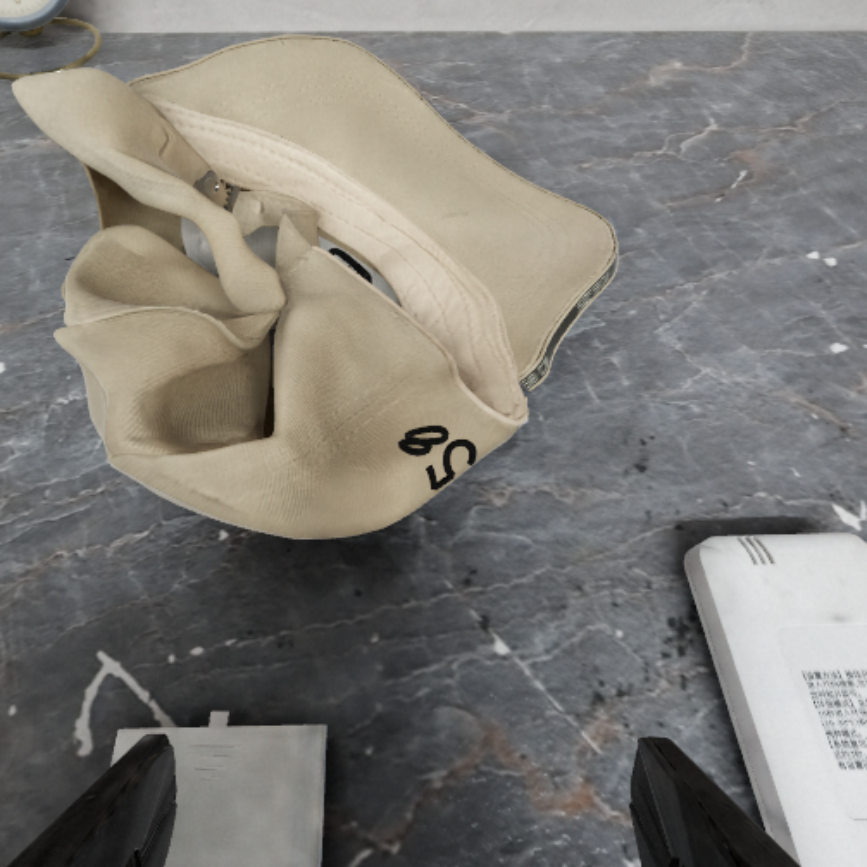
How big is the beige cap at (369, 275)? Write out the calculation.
Physical size ~ 19.8 cm
Edges: (60, 327), (615, 235)
Apparent size = sqrt((615 - 60)**2 + (327 - 235)**2) = 563 px
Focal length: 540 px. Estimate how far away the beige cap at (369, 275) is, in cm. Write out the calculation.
Distance = focal length * physical size / apparent size = 540 * 19.8 / 563 = 19.0 cm
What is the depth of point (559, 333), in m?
0.17
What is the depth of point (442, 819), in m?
0.14
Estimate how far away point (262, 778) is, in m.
0.13
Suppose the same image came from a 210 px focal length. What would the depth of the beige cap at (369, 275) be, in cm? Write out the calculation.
Distance = focal length * physical size / apparent size = 210 * 19.8 / 563 = 7.4 cm
